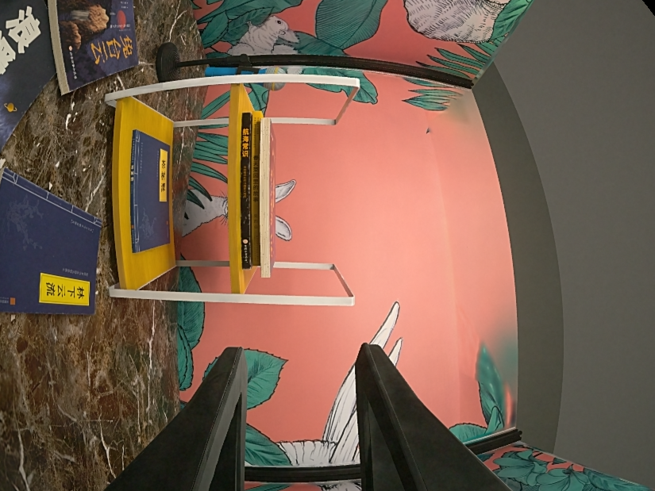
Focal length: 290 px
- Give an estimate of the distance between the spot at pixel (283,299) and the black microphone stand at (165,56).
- 525 millimeters.
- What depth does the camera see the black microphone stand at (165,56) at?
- 436 millimeters.
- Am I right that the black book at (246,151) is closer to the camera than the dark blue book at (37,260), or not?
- No.
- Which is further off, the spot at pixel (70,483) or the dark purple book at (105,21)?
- The dark purple book at (105,21).
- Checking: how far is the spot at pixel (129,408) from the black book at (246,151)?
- 439 millimeters.
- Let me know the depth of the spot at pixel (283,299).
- 366 millimeters.
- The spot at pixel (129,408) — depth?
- 343 millimeters.
